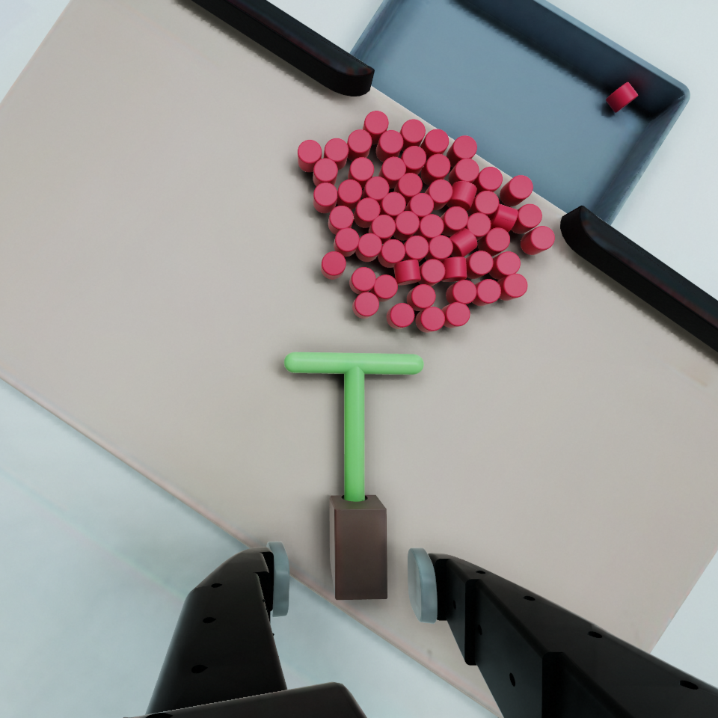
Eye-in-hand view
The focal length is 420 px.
Question: What's the move from fingertips to the point at (508, 48), per gripper axis? In millimeters, please.
Answer: right: 52 millimetres, up: 134 millimetres, forward: 30 millimetres

Question: You're looking through the wrist camera. How would you move to aim straight at the point at (518, 197)? In millimeters, please.
Answer: right: 43 millimetres, up: 82 millimetres

Question: How far ahead of the fingertips, along the approach axis, is the point at (191, 284)? In millimeters, please.
Answer: approx. 15 millimetres

Question: How far ahead along the tool axis is the point at (518, 197) from the TCP? In millimeters, please.
Answer: approx. 8 millimetres

